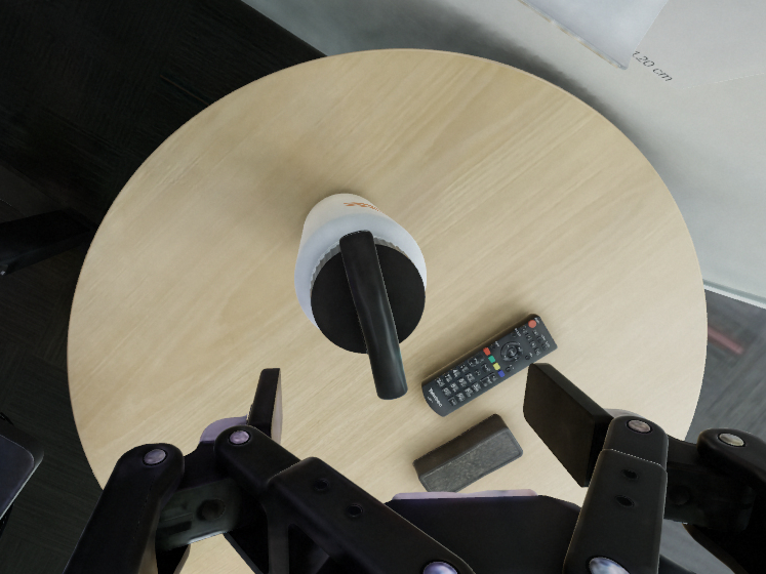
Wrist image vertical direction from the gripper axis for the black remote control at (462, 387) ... Down.
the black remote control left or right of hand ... Right.
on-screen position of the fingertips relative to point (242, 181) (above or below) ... Below.
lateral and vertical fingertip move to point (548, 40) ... Right 194 millimetres; up 189 millimetres.
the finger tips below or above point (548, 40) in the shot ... Below.
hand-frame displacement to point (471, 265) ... Right 146 millimetres; down 37 millimetres; forward 334 millimetres.
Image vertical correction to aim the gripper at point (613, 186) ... Up.
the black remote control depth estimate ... 518 millimetres.
